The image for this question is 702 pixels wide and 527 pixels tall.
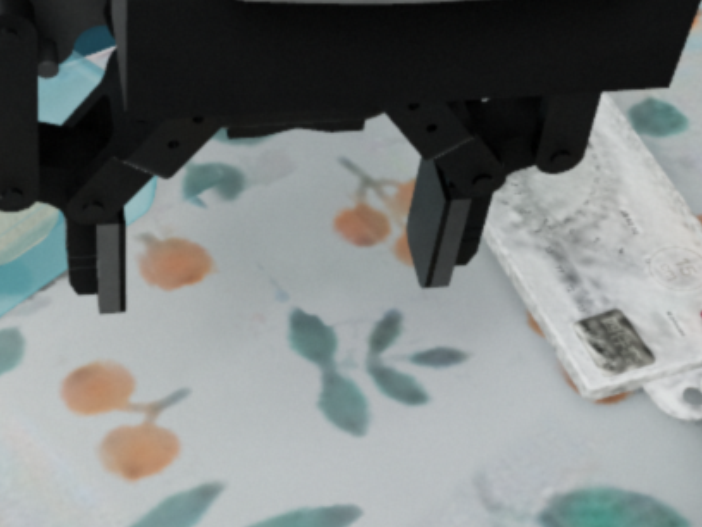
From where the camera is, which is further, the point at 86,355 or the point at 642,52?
the point at 86,355

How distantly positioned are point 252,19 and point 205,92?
0.016m

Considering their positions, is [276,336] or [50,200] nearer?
[50,200]

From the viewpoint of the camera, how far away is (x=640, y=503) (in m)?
0.514

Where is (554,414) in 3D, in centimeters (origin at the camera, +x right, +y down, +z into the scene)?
(6.8, 5.0, 53.6)

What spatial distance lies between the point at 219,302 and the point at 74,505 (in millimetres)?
97

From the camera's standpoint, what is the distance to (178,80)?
9.60 inches

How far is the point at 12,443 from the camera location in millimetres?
512

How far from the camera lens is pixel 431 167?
1.298 feet

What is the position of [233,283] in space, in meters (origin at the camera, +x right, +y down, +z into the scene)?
(-0.042, 0.007, 0.567)

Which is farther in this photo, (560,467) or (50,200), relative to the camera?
(560,467)

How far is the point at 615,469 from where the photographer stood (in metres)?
0.522

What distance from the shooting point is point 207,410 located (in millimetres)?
527

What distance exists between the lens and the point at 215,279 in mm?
567

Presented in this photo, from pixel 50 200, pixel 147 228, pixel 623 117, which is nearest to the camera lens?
pixel 50 200

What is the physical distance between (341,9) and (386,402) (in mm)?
308

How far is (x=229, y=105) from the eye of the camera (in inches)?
9.86

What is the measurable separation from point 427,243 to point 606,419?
15.8 centimetres

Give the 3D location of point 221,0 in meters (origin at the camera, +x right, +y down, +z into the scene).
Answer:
(-0.019, -0.038, 0.233)

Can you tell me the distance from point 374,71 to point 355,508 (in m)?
0.276

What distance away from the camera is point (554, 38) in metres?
0.253

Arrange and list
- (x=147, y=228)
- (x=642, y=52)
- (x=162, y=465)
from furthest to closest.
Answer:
(x=147, y=228)
(x=162, y=465)
(x=642, y=52)

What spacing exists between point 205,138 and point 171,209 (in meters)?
0.249
